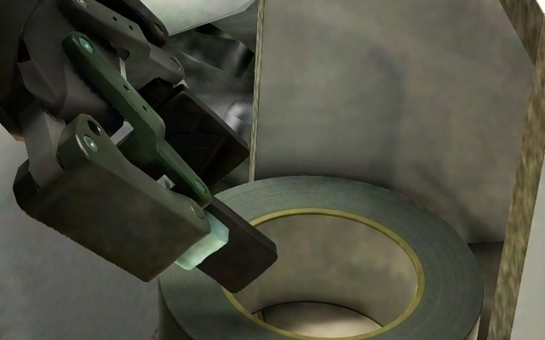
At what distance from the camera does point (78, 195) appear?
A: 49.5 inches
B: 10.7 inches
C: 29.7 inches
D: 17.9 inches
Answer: D
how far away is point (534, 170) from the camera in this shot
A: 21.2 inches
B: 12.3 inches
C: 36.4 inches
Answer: B
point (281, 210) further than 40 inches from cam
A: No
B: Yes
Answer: A
